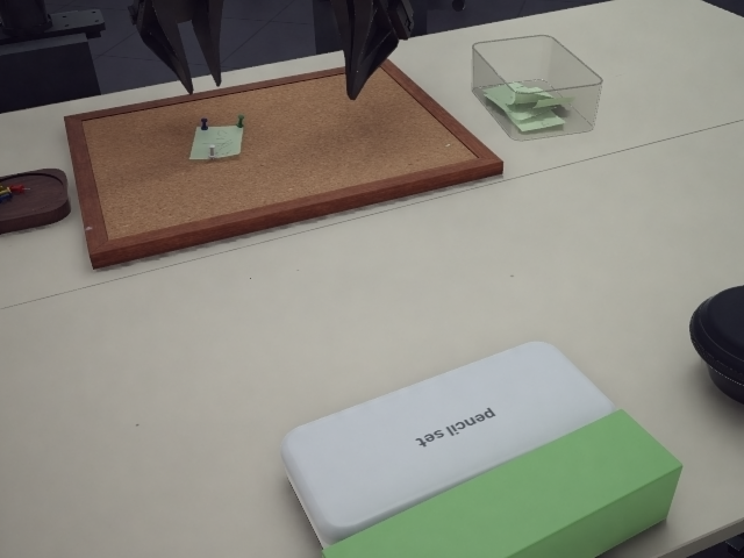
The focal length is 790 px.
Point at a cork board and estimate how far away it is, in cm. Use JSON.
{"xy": [319, 165], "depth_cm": 79.3}
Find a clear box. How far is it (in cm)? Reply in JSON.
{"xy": [556, 104], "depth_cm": 82.7}
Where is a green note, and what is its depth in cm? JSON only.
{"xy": [230, 136], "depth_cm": 84.8}
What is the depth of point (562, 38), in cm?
108.4
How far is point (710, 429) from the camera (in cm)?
51.7
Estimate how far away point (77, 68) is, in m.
1.073
